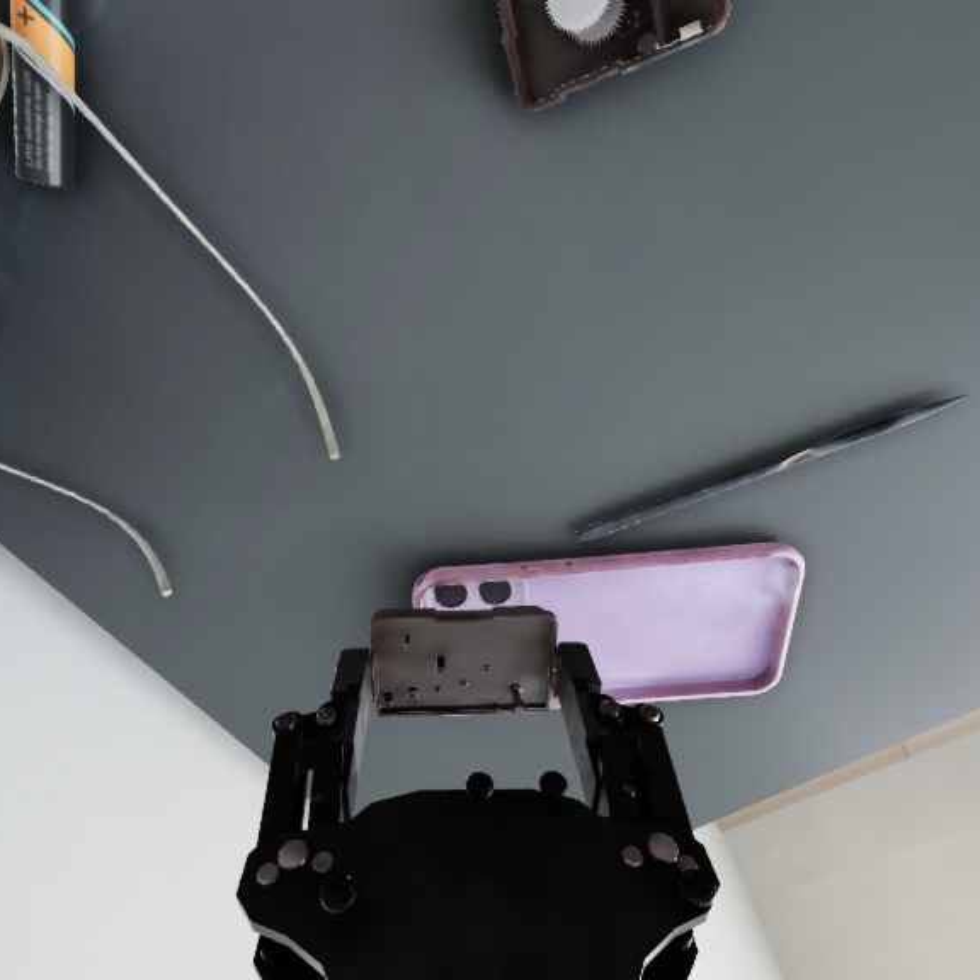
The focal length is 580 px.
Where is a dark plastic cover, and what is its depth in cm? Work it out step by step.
Location: (450, 654)
Opposite edges: (369, 660), (561, 660)
Size in pixels = 561 - 369 = 192 px
Actual size ≈ 5.7 cm
Distance from the camera = focal length · actual size / size in pixels = 580 · 5.7 / 192 = 17.2 cm
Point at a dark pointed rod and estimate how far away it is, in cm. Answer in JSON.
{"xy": [720, 484], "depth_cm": 22.2}
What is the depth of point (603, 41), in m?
0.16
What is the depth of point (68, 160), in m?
0.17
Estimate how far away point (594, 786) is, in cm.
13.6
